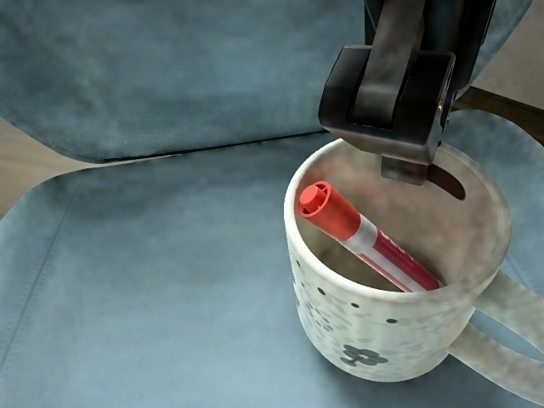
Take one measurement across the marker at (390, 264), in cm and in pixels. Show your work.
True size ≈ 1.7 cm
Endpoints: (382, 275), (402, 249)
Size in pixels = √((402 − 382)² + (275 − 249)²) = 33 px
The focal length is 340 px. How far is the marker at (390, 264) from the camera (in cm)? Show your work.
Distance = focal length × true size ÷ size in pixels = 340 × 1.7 ÷ 33 = 17.5 cm
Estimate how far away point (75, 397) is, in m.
0.217
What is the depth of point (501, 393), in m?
0.188
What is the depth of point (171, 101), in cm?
32.7
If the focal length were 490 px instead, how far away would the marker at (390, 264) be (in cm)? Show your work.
Distance = focal length × true size ÷ size in pixels = 490 × 1.7 ÷ 33 = 25.2 cm
